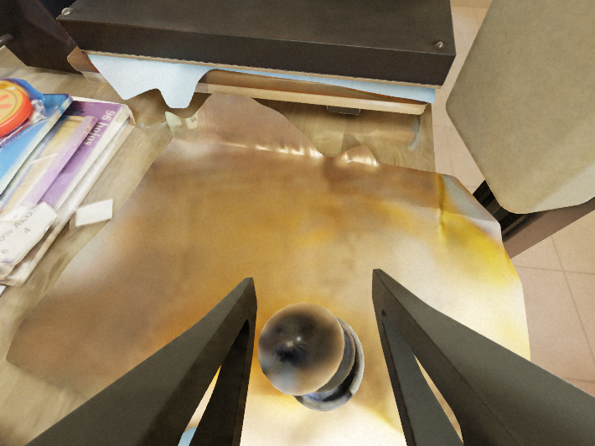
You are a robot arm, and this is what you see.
Relative to my fingers, the small white label at (79, 219) is on my left.
Relative to the jaws, the side-to-side position of the blue notebook at (12, 155) is 28 cm left.
The up/down offset of pixel (34, 419) from the tool axis, in the gripper frame, is 16 cm down.
Compared with the fingertips, the purple notebook at (96, 142) sits off to the side by 23 cm left.
The distance between the lens and the purple notebook at (96, 142) is 32 cm.
Right now, pixel (228, 183) is 23 cm from the gripper tips.
Ignoring sideways offset, the blue notebook at (12, 155) is ahead of the fingertips along the gripper's axis by 19 cm.
